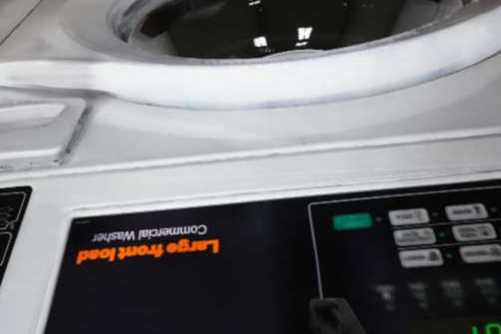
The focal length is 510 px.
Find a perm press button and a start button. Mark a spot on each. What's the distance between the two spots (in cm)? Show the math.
Perm press button: at (461, 234), depth ~ 30.4 cm
Start button: at (363, 217), depth ~ 32.2 cm
Difference across the image ~ 5.5 cm
Depth difference = 32.2 - 30.4 = 1.8 cm
Distance = sqrt(difference across the image**2 + depth difference**2) = sqrt(5.5**2 + 1.8**2) = 5.8 cm
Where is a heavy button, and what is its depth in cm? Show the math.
Position in the image: (432, 258)
Opposite edges: (400, 259), (441, 256)
Apparent size = sqrt((441 - 400)**2 + (259 - 256)**2) = 41 px
Actual size ~ 2.3 cm
Depth = focal length * actual size / apparent size = 510 * 2.3 / 41 = 28.6 cm
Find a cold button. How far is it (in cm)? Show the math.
Position in the image: (393, 217)
Opposite edges: (389, 218), (428, 215)
Apparent size = sqrt((428 - 389)**2 + (218 - 215)**2) = 39 px
Actual size ~ 2.3 cm
Depth = focal length * actual size / apparent size = 510 * 2.3 / 39 = 30.1 cm
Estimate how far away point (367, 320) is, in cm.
27.8
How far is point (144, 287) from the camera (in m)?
0.31
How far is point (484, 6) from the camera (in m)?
0.44
